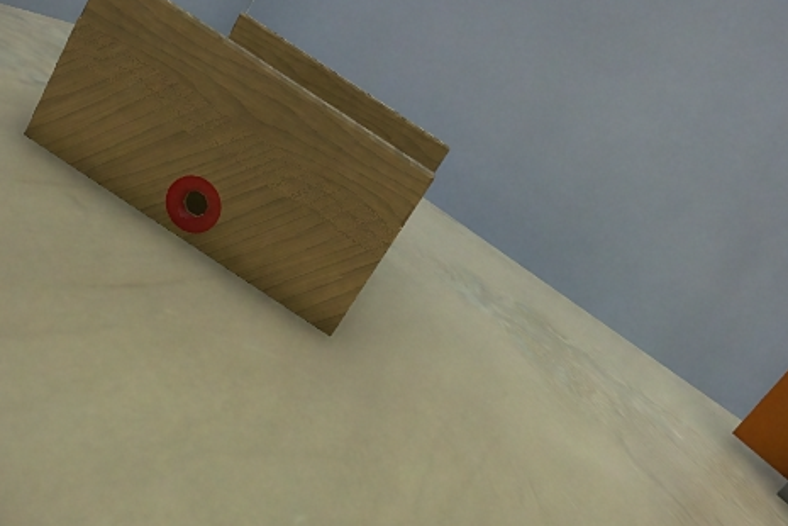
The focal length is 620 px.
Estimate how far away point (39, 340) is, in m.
0.116
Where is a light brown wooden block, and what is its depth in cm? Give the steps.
Position in the image: (143, 80)
Endpoints: (71, 33), (391, 242)
Apparent size = sqrt((391 - 71)^2 + (242 - 33)^2) = 382 px
Real size: about 10.7 cm
Depth = focal length * real size / apparent size = 620 * 10.7 / 382 = 17.4 cm
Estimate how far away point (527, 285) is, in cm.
39.8
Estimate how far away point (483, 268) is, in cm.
37.0
